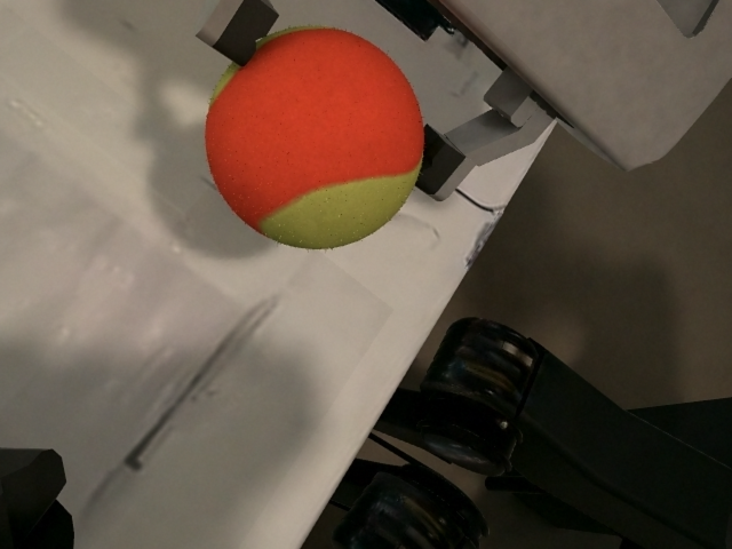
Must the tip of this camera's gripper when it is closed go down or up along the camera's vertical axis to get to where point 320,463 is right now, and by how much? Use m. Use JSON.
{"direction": "down", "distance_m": 0.059}

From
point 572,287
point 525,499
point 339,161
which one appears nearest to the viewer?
point 339,161

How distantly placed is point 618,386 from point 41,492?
1369 millimetres

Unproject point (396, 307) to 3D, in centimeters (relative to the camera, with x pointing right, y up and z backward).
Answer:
(1.5, -1.7, -30.8)

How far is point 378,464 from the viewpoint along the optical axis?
2.008 ft

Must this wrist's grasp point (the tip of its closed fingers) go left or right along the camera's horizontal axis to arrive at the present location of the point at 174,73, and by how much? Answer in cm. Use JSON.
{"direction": "left", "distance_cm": 9.9}

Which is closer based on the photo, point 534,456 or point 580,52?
point 580,52

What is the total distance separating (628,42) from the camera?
17.9 centimetres

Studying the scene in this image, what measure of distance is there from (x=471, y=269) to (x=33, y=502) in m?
1.21

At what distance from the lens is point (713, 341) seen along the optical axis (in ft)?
4.68

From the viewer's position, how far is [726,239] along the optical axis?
5.074 feet

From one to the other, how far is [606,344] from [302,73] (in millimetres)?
1290

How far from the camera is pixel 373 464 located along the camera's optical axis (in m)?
0.62

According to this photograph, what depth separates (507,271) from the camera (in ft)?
4.18

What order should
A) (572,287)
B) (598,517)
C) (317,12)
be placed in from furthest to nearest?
(572,287)
(598,517)
(317,12)

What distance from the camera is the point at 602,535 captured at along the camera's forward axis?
1.17 metres

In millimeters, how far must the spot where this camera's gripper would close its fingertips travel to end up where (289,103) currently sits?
111

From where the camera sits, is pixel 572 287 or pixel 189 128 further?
pixel 572 287

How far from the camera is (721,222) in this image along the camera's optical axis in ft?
5.11

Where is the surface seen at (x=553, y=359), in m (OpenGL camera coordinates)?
(0.181, -0.083, -0.588)

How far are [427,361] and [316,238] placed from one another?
99.7cm

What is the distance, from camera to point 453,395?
22.57 inches

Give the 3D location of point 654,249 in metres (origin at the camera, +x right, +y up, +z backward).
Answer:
(0.688, 0.059, -1.446)

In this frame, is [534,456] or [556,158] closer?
[534,456]

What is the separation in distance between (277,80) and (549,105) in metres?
0.09

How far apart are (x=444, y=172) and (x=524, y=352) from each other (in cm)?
42.1

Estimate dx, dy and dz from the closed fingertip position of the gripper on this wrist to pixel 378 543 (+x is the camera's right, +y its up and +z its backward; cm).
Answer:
(0.6, -19.3, -42.1)
